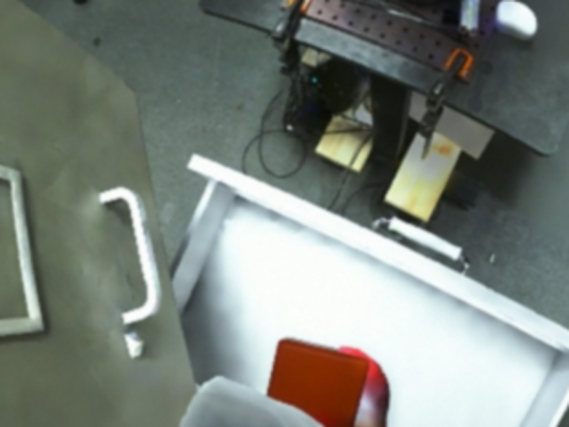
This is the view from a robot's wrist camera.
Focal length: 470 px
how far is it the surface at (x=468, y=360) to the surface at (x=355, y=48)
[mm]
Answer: 472 mm
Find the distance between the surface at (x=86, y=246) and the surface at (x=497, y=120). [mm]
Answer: 551 mm
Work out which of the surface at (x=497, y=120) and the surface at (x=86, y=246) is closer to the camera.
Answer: The surface at (x=86, y=246)
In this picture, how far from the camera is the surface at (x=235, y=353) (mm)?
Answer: 643 mm
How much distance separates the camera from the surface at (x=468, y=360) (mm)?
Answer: 581 mm
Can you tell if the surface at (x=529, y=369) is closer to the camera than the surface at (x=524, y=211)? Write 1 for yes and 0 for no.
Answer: 1
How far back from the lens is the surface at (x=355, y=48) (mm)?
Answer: 655 mm
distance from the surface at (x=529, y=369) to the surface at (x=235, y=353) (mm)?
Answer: 425 mm
